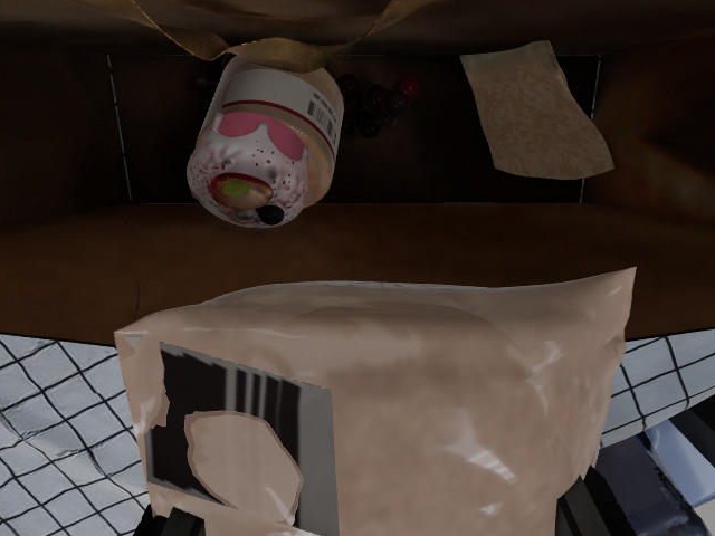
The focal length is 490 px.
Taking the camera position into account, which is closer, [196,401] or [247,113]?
[196,401]

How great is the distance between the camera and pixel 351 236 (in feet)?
1.00

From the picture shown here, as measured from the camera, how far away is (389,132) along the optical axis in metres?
0.41

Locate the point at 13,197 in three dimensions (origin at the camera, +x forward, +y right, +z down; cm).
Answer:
(27.9, -19.2, -4.0)

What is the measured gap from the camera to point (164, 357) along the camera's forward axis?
0.275 ft

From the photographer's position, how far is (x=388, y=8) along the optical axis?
0.14m

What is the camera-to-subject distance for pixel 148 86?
402mm

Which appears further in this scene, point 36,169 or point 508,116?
point 508,116

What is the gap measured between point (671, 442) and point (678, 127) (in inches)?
34.45

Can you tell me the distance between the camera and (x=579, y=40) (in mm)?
317

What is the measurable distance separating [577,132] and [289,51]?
8.23 inches

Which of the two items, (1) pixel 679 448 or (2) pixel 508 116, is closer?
(2) pixel 508 116

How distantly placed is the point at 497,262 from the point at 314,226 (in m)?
0.12

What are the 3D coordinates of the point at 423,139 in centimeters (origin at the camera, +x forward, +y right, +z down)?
(40.9, 5.6, -10.9)

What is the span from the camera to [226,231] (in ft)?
0.95

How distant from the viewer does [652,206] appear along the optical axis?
0.31 metres

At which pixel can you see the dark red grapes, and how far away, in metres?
(369, 117), 0.359 metres

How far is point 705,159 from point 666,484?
0.53 metres
